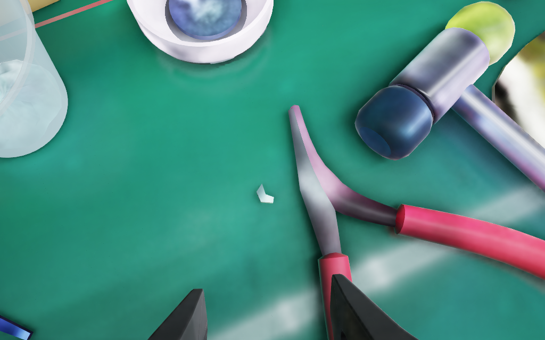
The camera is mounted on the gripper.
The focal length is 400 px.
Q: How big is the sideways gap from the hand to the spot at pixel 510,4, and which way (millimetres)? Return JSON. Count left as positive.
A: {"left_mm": -129}
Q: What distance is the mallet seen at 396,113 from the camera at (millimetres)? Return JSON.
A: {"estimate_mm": 160}
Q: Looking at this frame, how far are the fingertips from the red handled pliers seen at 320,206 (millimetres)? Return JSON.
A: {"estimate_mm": 66}
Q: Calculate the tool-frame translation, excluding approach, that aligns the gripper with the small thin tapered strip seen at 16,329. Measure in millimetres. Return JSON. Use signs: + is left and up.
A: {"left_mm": 102, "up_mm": -48}
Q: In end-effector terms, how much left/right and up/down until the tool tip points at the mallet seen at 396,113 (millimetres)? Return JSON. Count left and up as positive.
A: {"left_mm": -54, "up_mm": 32}
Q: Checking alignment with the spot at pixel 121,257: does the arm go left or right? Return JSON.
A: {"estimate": "left"}
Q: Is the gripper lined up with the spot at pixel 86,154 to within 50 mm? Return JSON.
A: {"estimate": false}
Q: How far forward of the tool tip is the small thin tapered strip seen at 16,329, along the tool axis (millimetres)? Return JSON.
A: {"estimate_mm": 36}
